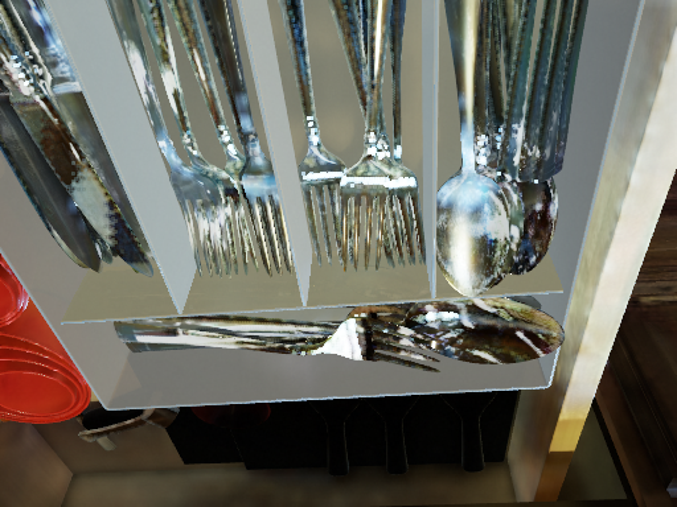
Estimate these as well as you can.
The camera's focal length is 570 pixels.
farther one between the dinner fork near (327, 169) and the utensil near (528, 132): dinner fork
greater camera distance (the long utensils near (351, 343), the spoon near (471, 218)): long utensils
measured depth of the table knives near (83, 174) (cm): 27.9
